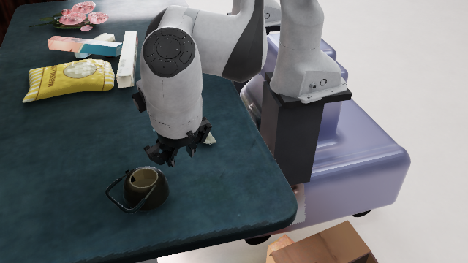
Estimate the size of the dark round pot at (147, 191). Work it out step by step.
True size ≈ 11.9 cm
Opposite edges: (107, 197), (168, 183)
Size in the image = sqrt((168 - 107)^2 + (197 - 183)^2) = 63 px
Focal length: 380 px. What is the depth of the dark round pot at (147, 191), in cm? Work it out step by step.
Depth = focal length * true size / size in the image = 380 * 11.9 / 63 = 71.8 cm
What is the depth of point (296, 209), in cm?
77.3
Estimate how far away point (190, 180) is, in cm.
82.9
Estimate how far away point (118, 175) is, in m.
0.839
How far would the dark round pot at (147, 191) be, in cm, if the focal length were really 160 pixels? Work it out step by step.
Depth = focal length * true size / size in the image = 160 * 11.9 / 63 = 30.2 cm
